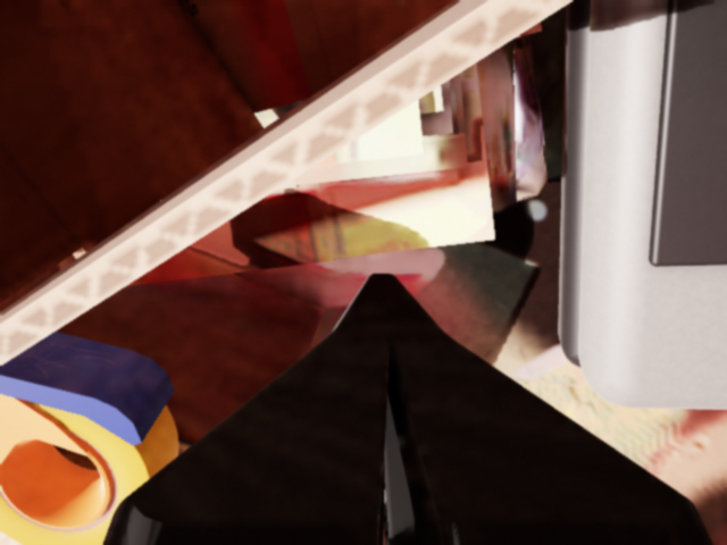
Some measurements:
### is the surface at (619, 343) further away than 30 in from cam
no

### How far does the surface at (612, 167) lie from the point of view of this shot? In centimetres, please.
around 47.7 cm

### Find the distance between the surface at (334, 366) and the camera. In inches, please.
around 3.0 in

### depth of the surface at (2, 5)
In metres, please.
around 0.262 m

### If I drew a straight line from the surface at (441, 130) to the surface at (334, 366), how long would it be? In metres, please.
around 0.447 m

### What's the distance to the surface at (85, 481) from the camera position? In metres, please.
around 0.491 m

